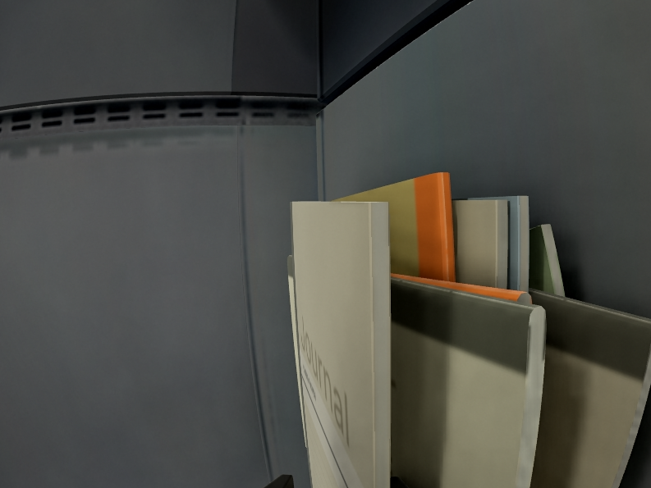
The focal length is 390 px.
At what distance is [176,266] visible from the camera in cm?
24.6

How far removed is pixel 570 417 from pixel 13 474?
363 millimetres

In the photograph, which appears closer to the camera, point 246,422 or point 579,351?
point 579,351

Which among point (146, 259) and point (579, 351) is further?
point (146, 259)

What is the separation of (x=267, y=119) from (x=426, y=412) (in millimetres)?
229

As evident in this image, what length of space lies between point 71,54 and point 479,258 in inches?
10.72

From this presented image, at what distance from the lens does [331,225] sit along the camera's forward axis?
83mm

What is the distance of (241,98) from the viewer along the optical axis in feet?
0.827

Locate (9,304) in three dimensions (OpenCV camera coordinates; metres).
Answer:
(-0.218, 0.043, 0.208)

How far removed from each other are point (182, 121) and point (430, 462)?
0.241 metres

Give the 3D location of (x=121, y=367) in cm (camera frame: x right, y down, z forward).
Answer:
(-14.1, 8.4, 23.6)

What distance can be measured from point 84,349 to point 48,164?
0.410 feet

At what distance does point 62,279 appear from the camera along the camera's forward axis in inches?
8.70

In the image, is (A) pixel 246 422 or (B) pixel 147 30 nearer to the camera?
(B) pixel 147 30

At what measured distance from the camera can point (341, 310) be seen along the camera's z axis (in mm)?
78

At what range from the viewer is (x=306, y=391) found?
14.5cm

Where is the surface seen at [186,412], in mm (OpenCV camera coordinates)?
(-100, 119, 251)

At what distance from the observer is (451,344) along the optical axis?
6.5 centimetres

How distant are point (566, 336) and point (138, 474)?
303 mm

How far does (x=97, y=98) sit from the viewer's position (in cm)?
21.8

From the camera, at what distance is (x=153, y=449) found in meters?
0.244
